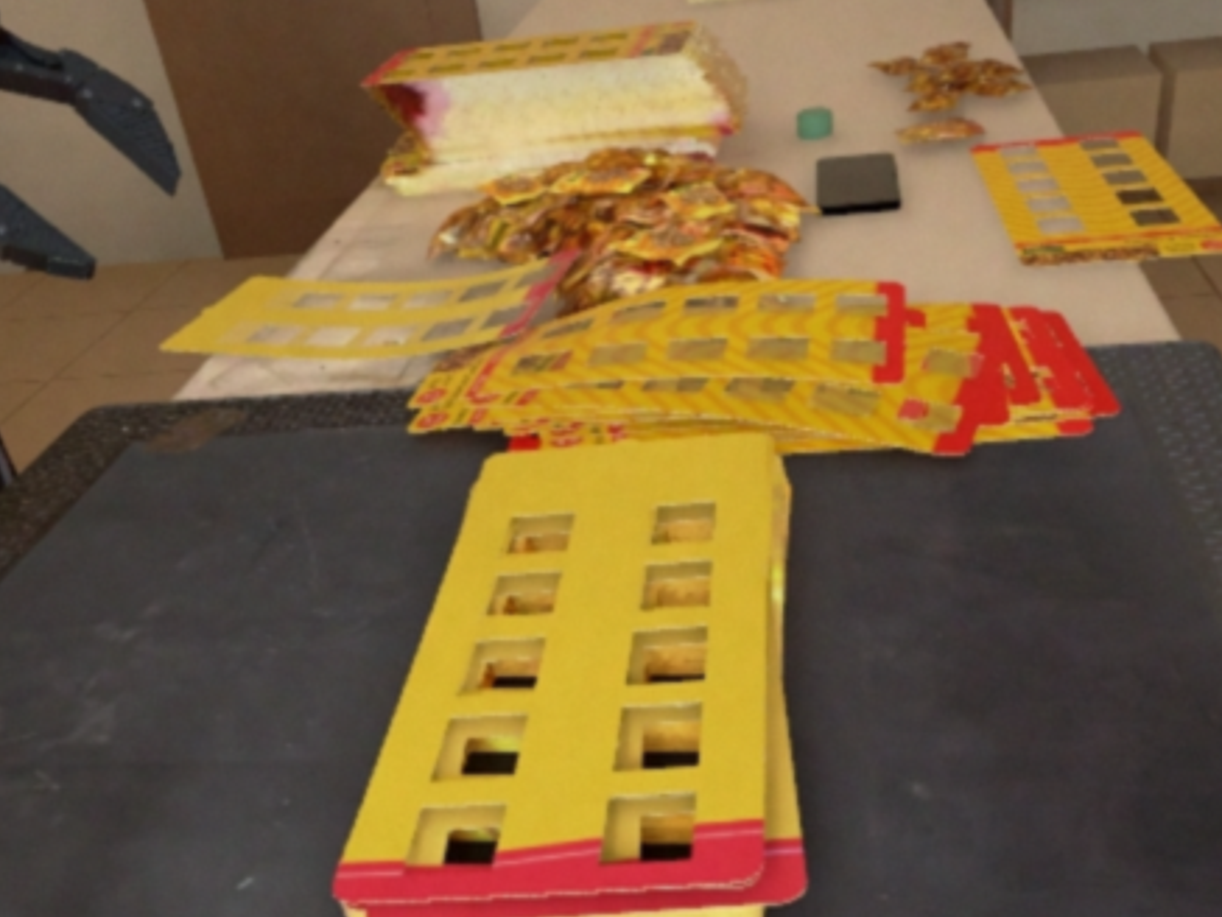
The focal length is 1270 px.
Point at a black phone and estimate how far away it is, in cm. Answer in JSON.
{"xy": [859, 171], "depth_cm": 121.3}
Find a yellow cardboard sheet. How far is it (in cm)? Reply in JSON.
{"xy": [781, 865], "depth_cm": 45.8}
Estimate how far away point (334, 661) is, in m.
0.64
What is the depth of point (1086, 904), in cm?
45.6
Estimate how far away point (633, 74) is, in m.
1.26
